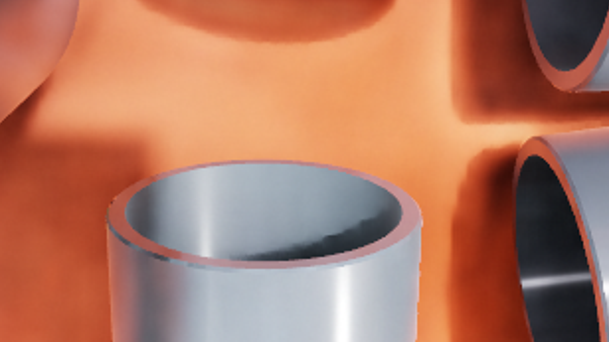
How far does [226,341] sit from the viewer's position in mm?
77

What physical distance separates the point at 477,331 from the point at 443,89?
0.030 m

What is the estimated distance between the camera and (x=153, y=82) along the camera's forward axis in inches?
3.95

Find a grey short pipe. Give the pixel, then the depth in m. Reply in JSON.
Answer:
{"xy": [295, 331], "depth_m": 0.077}

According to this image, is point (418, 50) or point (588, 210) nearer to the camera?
point (588, 210)

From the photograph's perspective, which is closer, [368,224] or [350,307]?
[350,307]

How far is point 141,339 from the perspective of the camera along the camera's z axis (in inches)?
3.21

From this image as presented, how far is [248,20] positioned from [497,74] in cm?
2.8

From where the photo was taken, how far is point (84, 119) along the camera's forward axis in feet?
0.333

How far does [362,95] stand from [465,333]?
0.105ft

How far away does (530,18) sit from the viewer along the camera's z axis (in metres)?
0.094

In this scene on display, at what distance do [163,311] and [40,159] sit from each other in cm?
3.3

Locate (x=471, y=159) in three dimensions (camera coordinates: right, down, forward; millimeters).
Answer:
(19, -1, 105)

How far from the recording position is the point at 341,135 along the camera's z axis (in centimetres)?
10.3

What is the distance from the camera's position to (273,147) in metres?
0.103

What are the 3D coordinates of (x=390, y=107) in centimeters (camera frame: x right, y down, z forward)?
(1.0, -0.7, 10.3)

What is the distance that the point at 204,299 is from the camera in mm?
76
